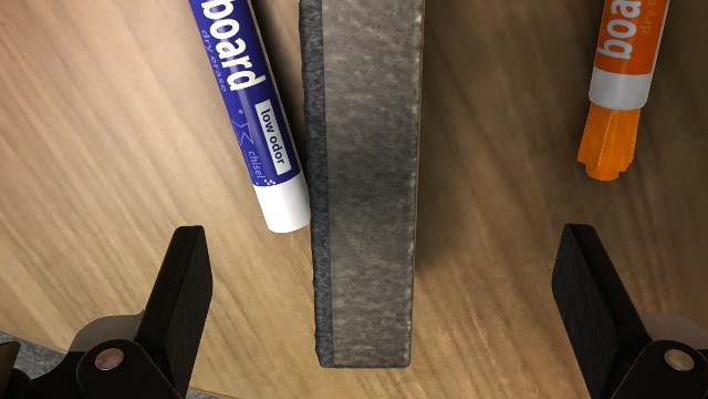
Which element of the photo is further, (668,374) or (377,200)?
(377,200)

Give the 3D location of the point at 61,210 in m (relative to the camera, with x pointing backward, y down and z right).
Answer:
(-0.232, 0.004, -0.108)

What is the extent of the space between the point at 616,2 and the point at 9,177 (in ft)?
0.691

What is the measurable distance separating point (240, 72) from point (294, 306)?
0.102 metres

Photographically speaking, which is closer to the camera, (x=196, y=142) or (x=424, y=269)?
(x=196, y=142)

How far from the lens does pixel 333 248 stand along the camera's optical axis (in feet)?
0.587

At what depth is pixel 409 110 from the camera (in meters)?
0.160

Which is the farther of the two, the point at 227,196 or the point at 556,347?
the point at 556,347

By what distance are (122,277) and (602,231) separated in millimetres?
184

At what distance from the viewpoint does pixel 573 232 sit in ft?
0.472

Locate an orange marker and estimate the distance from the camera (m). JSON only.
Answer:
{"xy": [621, 53], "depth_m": 0.187}

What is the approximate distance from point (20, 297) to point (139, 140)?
0.292 ft

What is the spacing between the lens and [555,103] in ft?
0.693

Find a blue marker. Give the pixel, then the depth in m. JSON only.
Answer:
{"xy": [254, 133], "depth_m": 0.199}

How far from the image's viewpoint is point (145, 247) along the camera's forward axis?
23.9 cm

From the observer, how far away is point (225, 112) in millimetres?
214

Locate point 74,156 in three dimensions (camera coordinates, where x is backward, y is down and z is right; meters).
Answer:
(-0.222, -0.015, -0.098)

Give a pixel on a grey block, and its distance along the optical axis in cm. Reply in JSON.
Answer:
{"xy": [357, 79], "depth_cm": 15.6}

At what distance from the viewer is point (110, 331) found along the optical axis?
12.4 centimetres

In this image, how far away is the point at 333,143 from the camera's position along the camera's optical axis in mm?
164
